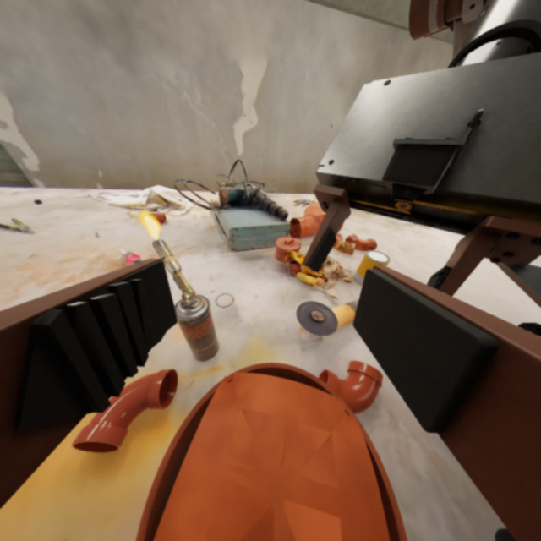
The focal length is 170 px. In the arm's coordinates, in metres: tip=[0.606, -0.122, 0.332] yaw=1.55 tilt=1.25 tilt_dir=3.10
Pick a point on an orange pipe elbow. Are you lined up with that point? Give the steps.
Orange pipe elbow: at (144, 398)
Going straight down, the gripper lands at: (253, 436)
Error right in the picture ≈ -0.201 m
Error up in the picture ≈ 0.037 m
Picture right, in the arm's axes = (cos(yaw), sin(yaw)) = (cos(1.55), sin(1.55)) = (0.021, 1.000)
Picture up, in the arm's axes = (-sin(yaw), cos(yaw)) = (-1.000, 0.021)
Move = error right × picture right + error up × picture up = -0.201 × (0.021, 1.000) + 0.037 × (-1.000, 0.021) = (-0.041, -0.200) m
Target = tip + move = (0.606, -0.122) + (-0.041, -0.200) = (0.565, -0.322) m
Length of the move = √((-0.041)² + (-0.200)²) = 0.204 m
Lined up (within 0.02 m)? 0.204 ≥ 0.02, so no
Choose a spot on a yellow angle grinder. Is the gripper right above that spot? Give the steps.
Yellow angle grinder: at (317, 323)
Going straight down, the gripper lands at: (253, 436)
Error right in the picture ≈ 0.135 m
Error up in the picture ≈ 0.191 m
Picture right, in the arm's axes = (cos(yaw), sin(yaw)) = (cos(1.55), sin(1.55)) = (0.021, 1.000)
Picture up, in the arm's axes = (-sin(yaw), cos(yaw)) = (-1.000, 0.021)
Move = error right × picture right + error up × picture up = 0.135 × (0.021, 1.000) + 0.191 × (-1.000, 0.021) = (-0.188, 0.139) m
Target = tip + move = (0.606, -0.122) + (-0.188, 0.139) = (0.418, 0.017) m
Length of the move = √((-0.188)² + 0.139²) = 0.234 m
Lined up (within 0.02 m)? 0.234 ≥ 0.02, so no
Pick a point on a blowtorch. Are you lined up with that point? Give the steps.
Blowtorch: at (198, 340)
Going straight down, the gripper lands at: (253, 436)
Error right in the picture ≈ -0.129 m
Error up in the picture ≈ 0.127 m
Picture right, in the arm's axes = (cos(yaw), sin(yaw)) = (cos(1.55), sin(1.55)) = (0.021, 1.000)
Picture up, in the arm's axes = (-sin(yaw), cos(yaw)) = (-1.000, 0.021)
Move = error right × picture right + error up × picture up = -0.129 × (0.021, 1.000) + 0.127 × (-1.000, 0.021) = (-0.130, -0.126) m
Target = tip + move = (0.606, -0.122) + (-0.130, -0.126) = (0.476, -0.248) m
Length of the move = √((-0.130)² + (-0.126)²) = 0.181 m
Lined up (within 0.02 m)? 0.181 ≥ 0.02, so no
